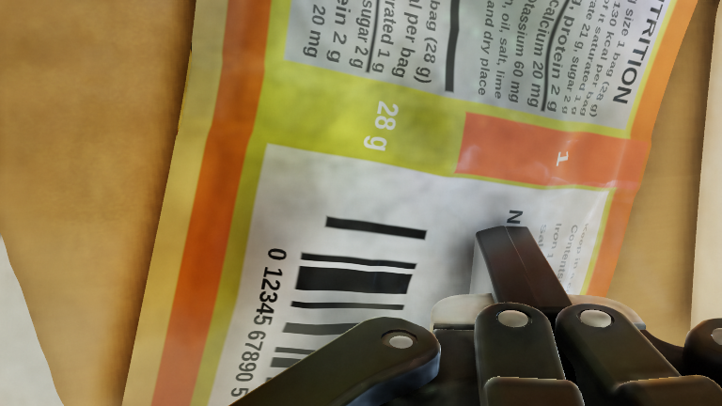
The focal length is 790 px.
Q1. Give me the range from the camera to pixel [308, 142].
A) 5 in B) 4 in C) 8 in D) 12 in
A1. A

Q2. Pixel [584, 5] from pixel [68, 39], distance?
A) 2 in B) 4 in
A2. B

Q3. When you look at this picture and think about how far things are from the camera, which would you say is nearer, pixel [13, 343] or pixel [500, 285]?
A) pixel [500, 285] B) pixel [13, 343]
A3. B

